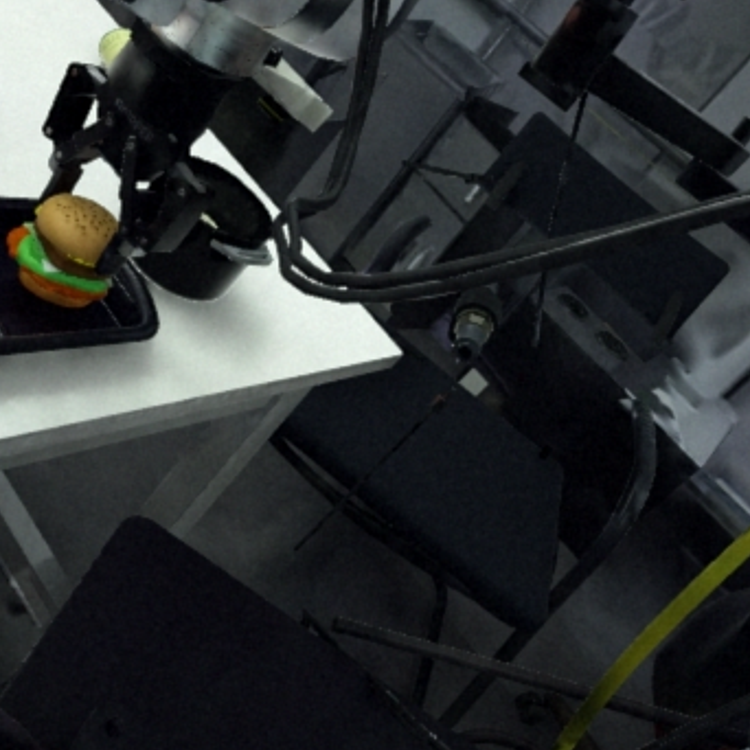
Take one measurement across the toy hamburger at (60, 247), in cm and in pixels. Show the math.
Real span ≈ 7.7 cm
Edge pixels: (54, 302), (67, 193)
Span in pixels = √((67 - 54)² + (302 - 193)²) = 110 px
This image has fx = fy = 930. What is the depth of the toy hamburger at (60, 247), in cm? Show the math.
Depth = focal length × real span / span in pixels = 930 × 7.7 / 110 = 65.1 cm
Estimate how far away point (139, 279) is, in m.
0.728
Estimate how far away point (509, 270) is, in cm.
25.6
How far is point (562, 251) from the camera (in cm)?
24.9
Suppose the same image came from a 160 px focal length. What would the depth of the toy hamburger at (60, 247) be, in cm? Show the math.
Depth = focal length × real span / span in pixels = 160 × 7.7 / 110 = 11.2 cm
